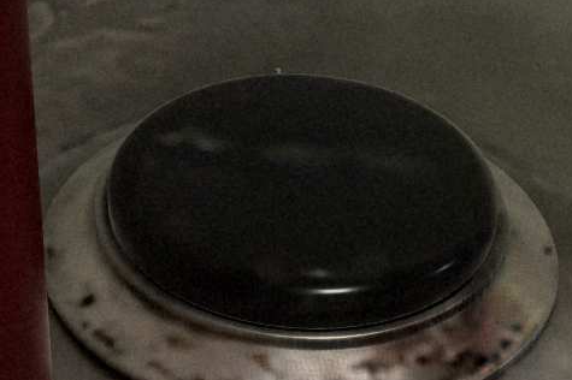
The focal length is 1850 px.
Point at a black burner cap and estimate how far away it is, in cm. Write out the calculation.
Pixel: (284, 248)
Edges: (108, 187), (497, 215)
Size in pixels = √((497 - 108)² + (215 - 187)²) = 390 px
Physical size ≈ 7.4 cm
Distance = focal length × physical size / size in pixels = 1850 × 7.4 / 390 = 35.1 cm
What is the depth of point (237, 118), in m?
0.37
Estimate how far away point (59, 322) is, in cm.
35.1
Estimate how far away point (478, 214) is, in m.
0.35
